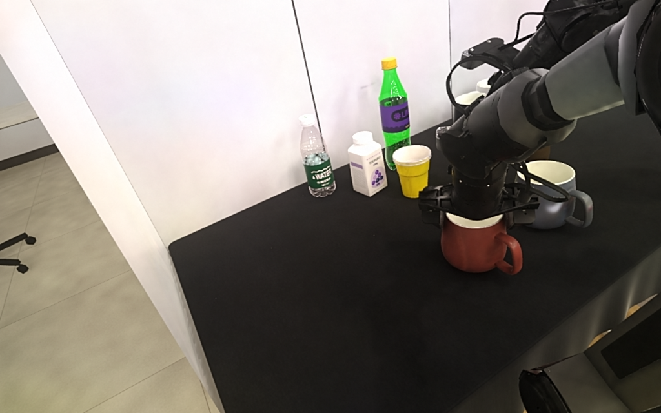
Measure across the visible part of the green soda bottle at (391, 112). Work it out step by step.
True size ≈ 6.0 cm
Edges: (380, 114), (408, 111)
Size in pixels = √((408 - 380)² + (114 - 111)²) = 28 px
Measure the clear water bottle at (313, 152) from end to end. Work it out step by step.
True size ≈ 17.9 cm
Edges: (305, 114), (324, 196)
Size in pixels = √((324 - 305)² + (196 - 114)²) = 84 px
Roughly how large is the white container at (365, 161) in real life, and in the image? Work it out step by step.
True size ≈ 13.5 cm
Edges: (361, 131), (372, 195)
Size in pixels = √((372 - 361)² + (195 - 131)²) = 65 px
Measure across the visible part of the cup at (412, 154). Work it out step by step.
True size ≈ 7.4 cm
Edges: (392, 154), (430, 154)
Size in pixels = 430 - 392 = 38 px
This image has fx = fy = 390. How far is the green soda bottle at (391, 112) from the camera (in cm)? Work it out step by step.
Distance = focal length × true size / size in pixels = 390 × 6.0 / 28 = 83.6 cm
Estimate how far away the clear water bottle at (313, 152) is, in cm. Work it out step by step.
Distance = focal length × true size / size in pixels = 390 × 17.9 / 84 = 83.1 cm
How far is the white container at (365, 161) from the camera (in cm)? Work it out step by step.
Distance = focal length × true size / size in pixels = 390 × 13.5 / 65 = 81.0 cm
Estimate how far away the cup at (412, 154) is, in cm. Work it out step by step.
Distance = focal length × true size / size in pixels = 390 × 7.4 / 38 = 75.9 cm
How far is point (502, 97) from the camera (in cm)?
28.0
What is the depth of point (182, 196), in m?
0.80
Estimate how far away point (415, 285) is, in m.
0.58
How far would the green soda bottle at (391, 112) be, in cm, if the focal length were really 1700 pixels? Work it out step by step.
Distance = focal length × true size / size in pixels = 1700 × 6.0 / 28 = 364.3 cm
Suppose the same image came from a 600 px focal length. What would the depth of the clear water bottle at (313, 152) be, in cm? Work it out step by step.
Distance = focal length × true size / size in pixels = 600 × 17.9 / 84 = 127.9 cm
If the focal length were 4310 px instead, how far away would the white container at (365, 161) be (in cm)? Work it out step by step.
Distance = focal length × true size / size in pixels = 4310 × 13.5 / 65 = 895.2 cm
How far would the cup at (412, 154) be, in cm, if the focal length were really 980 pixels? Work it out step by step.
Distance = focal length × true size / size in pixels = 980 × 7.4 / 38 = 190.8 cm
